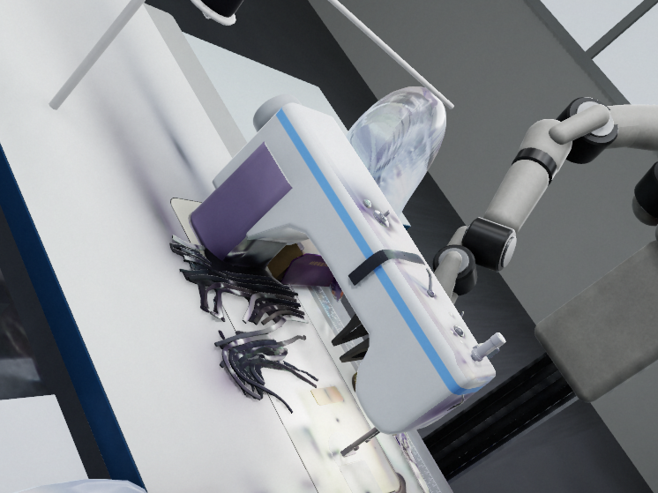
Q1. Range to pixel (153, 409)?
A1. Relative to the camera, pixel (153, 409) sits at a depth of 83.2cm.

Q2. How far away does the white sewing machine seen at (298, 184) sit from the point where this was shot?
A2. Looking through the camera, the white sewing machine seen at (298, 184) is about 102.7cm away.

Q3. I need to know which of pixel (489, 212) and pixel (377, 400) is farther from the camera.
A3. Of pixel (489, 212) and pixel (377, 400), the more distant from the viewpoint is pixel (489, 212).

Q4. How far is pixel (114, 212) from me, looking through this camera?
A4. Relative to the camera, pixel (114, 212) sits at a depth of 100.2cm.

Q5. the depth at pixel (105, 222)?
A5. The distance from the camera to pixel (105, 222) is 97.5cm.

Q6. Let me know the depth of pixel (260, 151).
A6. Looking through the camera, pixel (260, 151) is about 106.0cm away.

